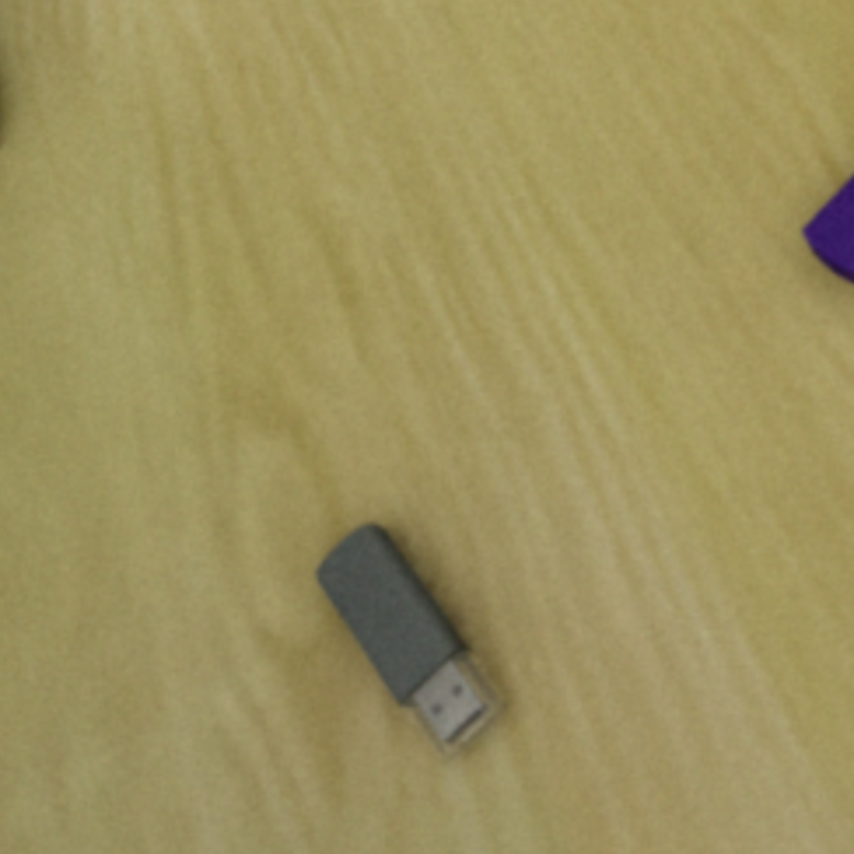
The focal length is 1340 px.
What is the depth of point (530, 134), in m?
0.341
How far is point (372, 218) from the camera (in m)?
0.351
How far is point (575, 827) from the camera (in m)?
0.271
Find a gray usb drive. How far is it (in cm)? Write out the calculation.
Position in the image: (376, 565)
Edge pixels: (354, 634), (424, 584)
Span in the image = √((424 - 354)² + (634 - 584)²) = 86 px
True span ≈ 1.9 cm
Distance from the camera = focal length · true span / span in the image = 1340 · 1.9 / 86 = 29.6 cm
